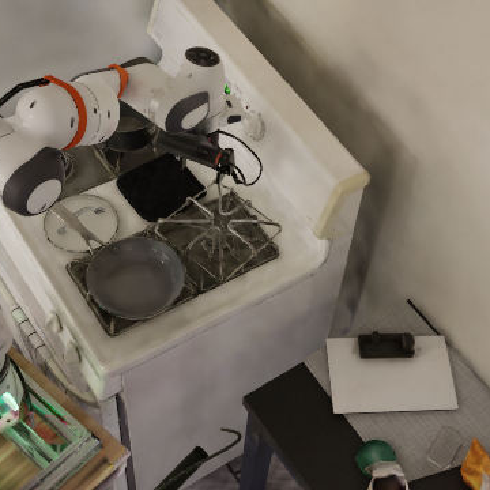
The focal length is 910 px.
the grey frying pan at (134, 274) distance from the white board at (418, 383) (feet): 2
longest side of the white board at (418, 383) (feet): 1
